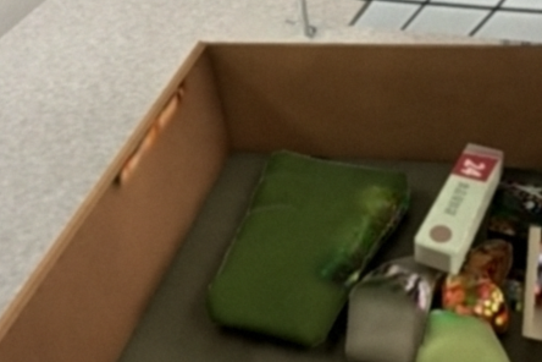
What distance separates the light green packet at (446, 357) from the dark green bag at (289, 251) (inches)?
6.3 inches
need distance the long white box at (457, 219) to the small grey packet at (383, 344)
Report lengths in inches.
4.7 inches
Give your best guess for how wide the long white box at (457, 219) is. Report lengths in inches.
1.7 inches
